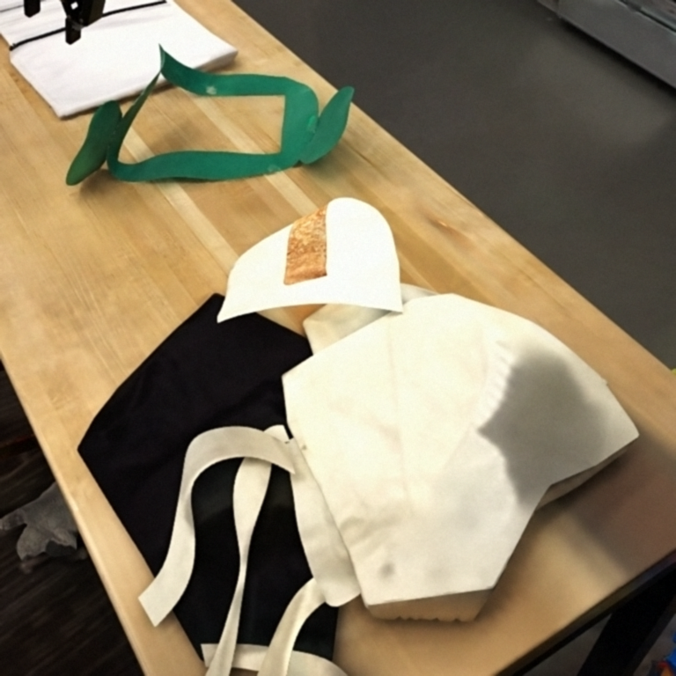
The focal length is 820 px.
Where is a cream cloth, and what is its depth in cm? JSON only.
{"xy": [383, 473], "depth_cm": 72.3}
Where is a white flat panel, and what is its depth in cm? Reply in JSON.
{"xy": [282, 268], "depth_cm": 90.1}
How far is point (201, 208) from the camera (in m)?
1.050
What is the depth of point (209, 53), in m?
1.278
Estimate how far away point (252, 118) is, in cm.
119.5
